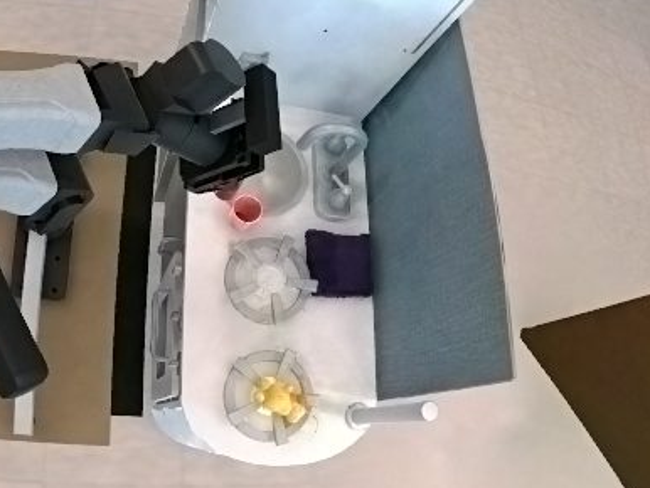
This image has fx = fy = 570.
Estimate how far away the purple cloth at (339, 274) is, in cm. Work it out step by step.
Actual span ≈ 10.3 cm
Edge pixels: (339, 234), (339, 299)
Apparent span = 299 - 234 = 65 px
Distance = focal length * actual span / apparent span = 570 * 10.3 / 65 = 90.3 cm
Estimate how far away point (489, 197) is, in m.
0.627
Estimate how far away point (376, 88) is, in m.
0.872
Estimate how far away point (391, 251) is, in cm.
84.8
